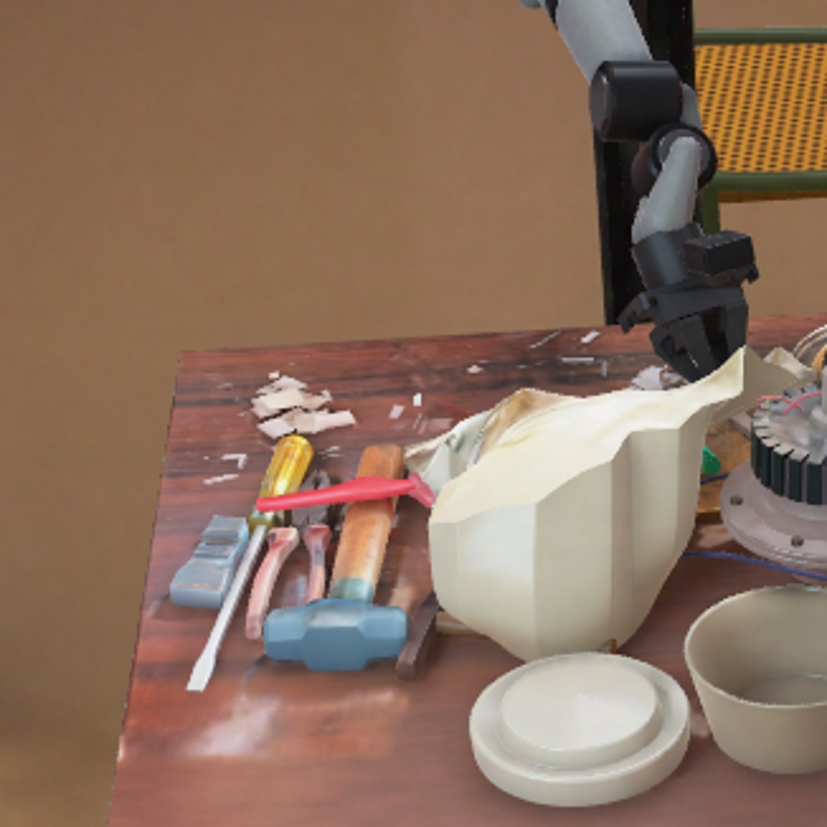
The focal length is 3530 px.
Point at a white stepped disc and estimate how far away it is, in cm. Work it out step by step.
Position in the image: (615, 731)
Opposite edges: (469, 729), (690, 729)
Apparent size = 690 - 469 = 221 px
Physical size ≈ 14.7 cm
Depth = focal length · physical size / apparent size = 3530 · 14.7 / 221 = 234.8 cm
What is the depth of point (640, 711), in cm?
233.9
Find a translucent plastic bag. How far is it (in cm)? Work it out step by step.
Position in the image: (587, 544)
Opposite edges: (605, 393), (648, 613)
Apparent size = √((648 - 605)² + (613 - 393)²) = 224 px
Physical size ≈ 16.0 cm
Depth = focal length · physical size / apparent size = 3530 · 16.0 / 224 = 252.1 cm
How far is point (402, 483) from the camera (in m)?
2.601
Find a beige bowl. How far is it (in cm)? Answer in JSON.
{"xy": [823, 711], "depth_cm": 228.8}
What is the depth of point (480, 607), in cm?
241.0
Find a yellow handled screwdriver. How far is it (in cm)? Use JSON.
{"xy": [201, 676], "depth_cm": 244.7}
